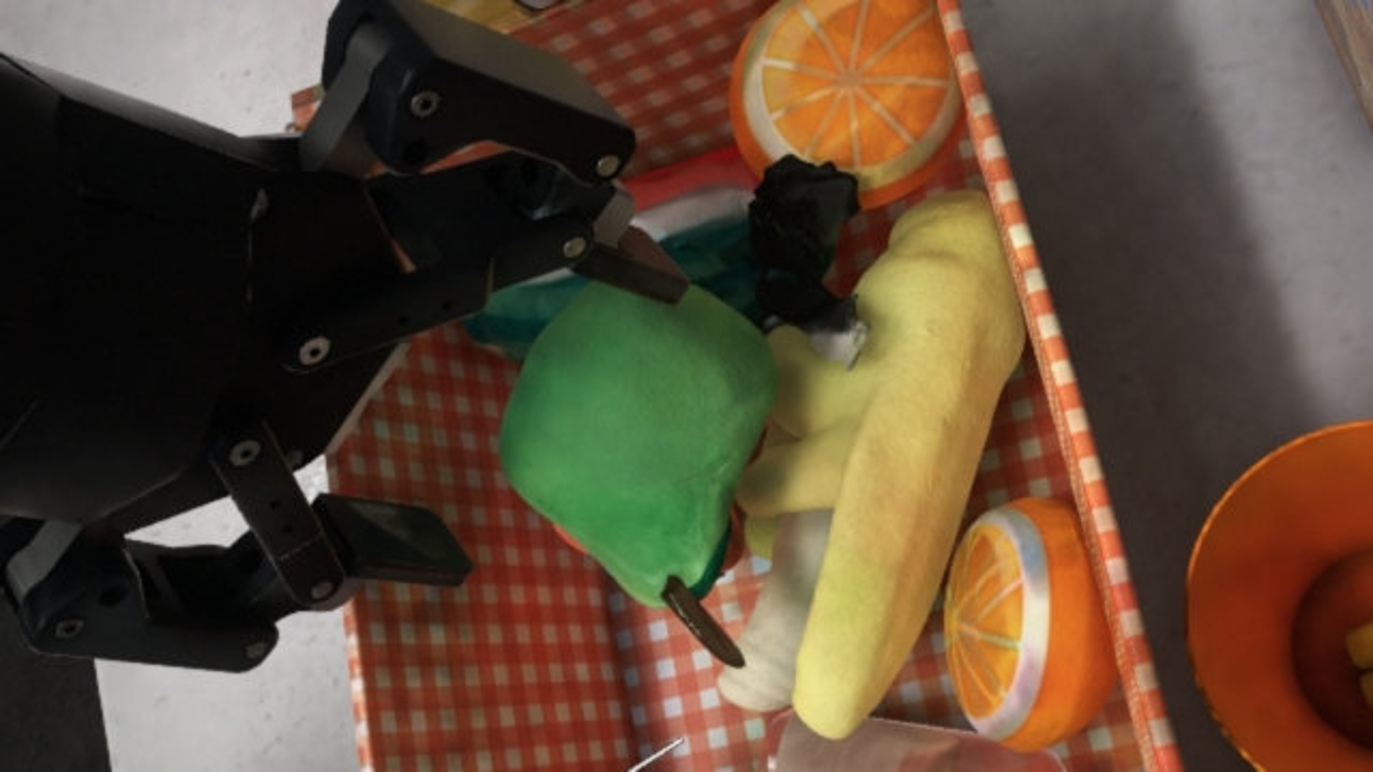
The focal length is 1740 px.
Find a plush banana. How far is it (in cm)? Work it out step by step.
Pixel: (869, 552)
Edges: (765, 711), (948, 191)
Size in pixels = sqrt((948 - 765)^2 + (711 - 191)^2) = 551 px
Physical size: about 13.6 cm
Depth = focal length * physical size / size in pixels = 1740 * 13.6 / 551 = 42.9 cm
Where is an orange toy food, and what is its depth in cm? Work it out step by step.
Pixel: (1011, 631)
Edges: (994, 508), (1053, 746)
Size in pixels = sqrt((1053 - 994)^2 + (746 - 508)^2) = 245 px
Physical size: about 5.4 cm
Depth = focal length * physical size / size in pixels = 1740 * 5.4 / 245 = 38.4 cm
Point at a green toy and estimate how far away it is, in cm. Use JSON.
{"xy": [610, 423], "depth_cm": 39.6}
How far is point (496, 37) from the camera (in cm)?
32.6
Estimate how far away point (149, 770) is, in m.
0.546
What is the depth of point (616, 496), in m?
0.398
